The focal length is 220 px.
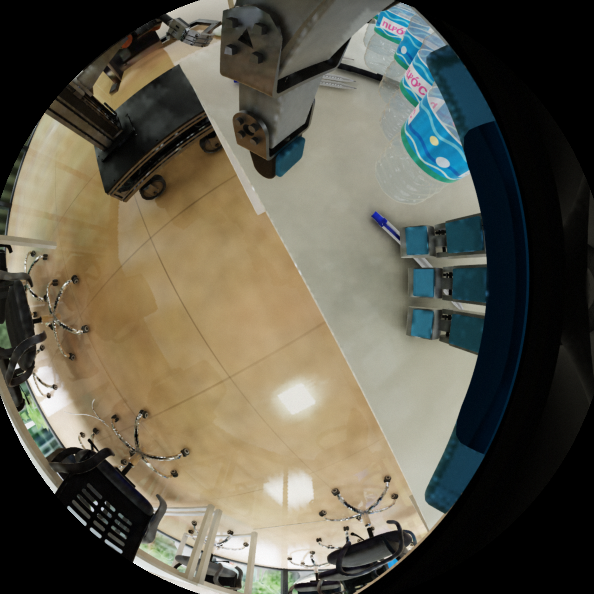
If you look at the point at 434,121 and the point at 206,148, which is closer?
the point at 434,121

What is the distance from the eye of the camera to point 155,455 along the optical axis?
833 millimetres

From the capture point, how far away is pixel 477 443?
21 millimetres

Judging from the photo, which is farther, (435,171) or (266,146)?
(435,171)

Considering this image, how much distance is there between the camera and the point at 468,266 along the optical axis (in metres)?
0.113

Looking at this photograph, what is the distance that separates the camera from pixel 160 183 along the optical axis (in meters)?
0.800

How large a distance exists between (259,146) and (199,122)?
0.931m

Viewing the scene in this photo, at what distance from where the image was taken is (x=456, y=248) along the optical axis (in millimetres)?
116

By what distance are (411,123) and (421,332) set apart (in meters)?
0.152

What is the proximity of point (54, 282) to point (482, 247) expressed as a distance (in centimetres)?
201.4

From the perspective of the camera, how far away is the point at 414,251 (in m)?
0.147

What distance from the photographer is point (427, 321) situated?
0.148m

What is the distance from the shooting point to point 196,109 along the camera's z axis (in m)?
0.508

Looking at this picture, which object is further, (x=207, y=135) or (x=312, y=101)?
(x=207, y=135)

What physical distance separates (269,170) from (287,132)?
2.5cm

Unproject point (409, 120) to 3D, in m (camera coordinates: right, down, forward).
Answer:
(0.071, -0.112, 0.091)

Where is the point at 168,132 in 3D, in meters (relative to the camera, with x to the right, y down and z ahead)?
(-0.457, -0.584, 0.512)

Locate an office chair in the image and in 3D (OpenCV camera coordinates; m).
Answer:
[140,450], at (-0.949, 0.935, 0.822)
